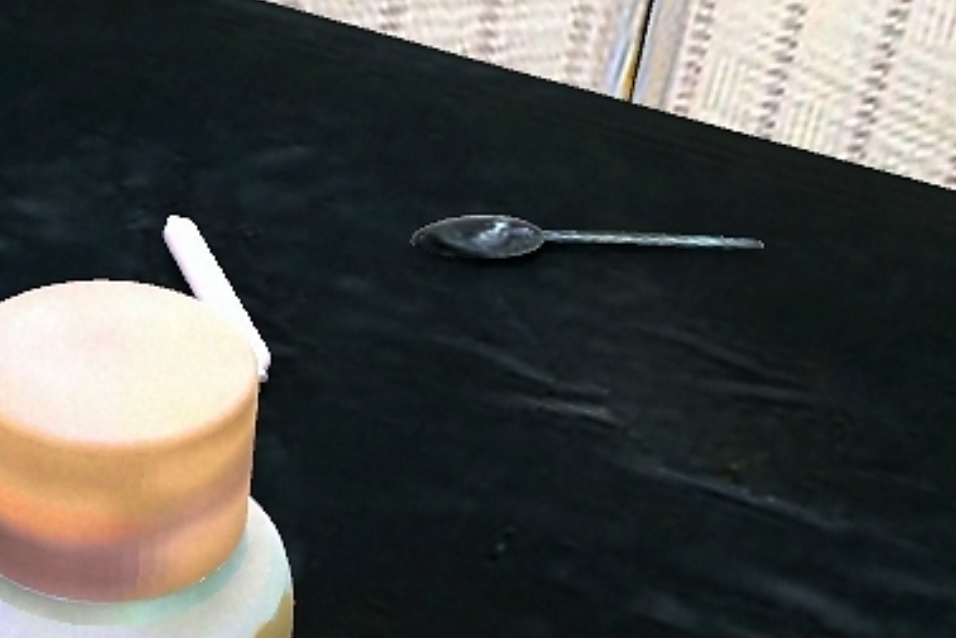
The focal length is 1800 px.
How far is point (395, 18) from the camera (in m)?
1.062
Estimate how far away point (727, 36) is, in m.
1.086
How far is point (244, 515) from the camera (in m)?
0.251
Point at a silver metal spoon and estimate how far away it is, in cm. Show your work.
Position in the image: (517, 241)
Edges: (412, 236), (704, 236)
Size in pixels = 704 - 412 = 292 px
Physical size: about 10.6 cm
Distance from the camera = focal length * physical size / size in pixels = 1800 * 10.6 / 292 = 65.3 cm
